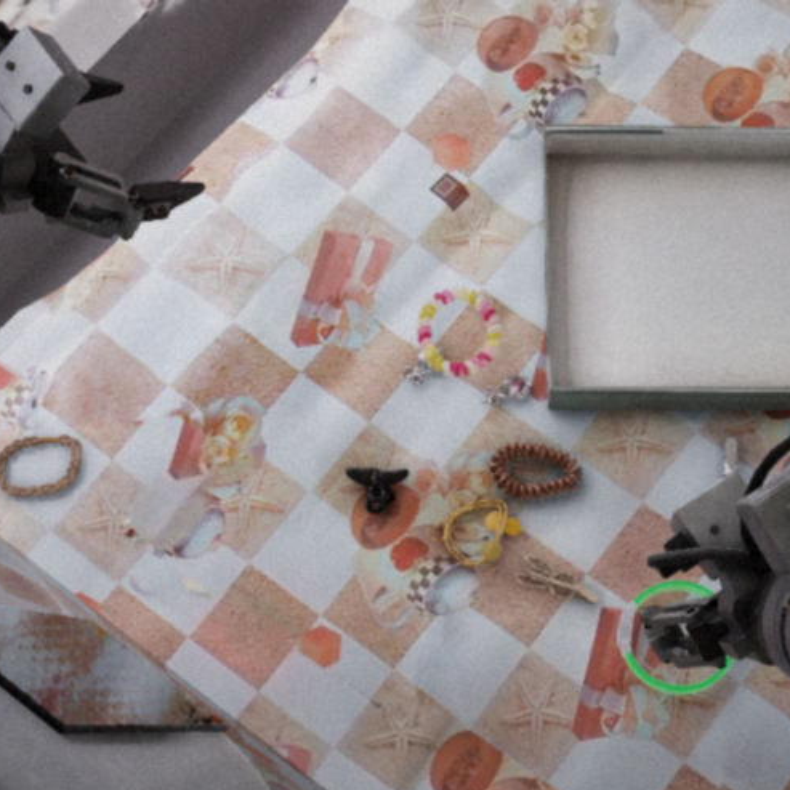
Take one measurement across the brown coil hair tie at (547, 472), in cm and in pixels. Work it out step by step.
Physical span ~ 6.6 cm
Opposite edges: (488, 467), (581, 476)
Span in the image = sqrt((581 - 488)**2 + (476 - 467)**2) = 93 px
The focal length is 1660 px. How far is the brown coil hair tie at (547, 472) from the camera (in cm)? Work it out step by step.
Depth = focal length * physical span / span in the image = 1660 * 6.6 / 93 = 117.8 cm
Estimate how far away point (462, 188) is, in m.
1.269
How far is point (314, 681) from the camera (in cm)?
114.0
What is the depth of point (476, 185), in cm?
127.1
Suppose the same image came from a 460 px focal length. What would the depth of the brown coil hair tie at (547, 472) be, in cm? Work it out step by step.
Depth = focal length * physical span / span in the image = 460 * 6.6 / 93 = 32.6 cm
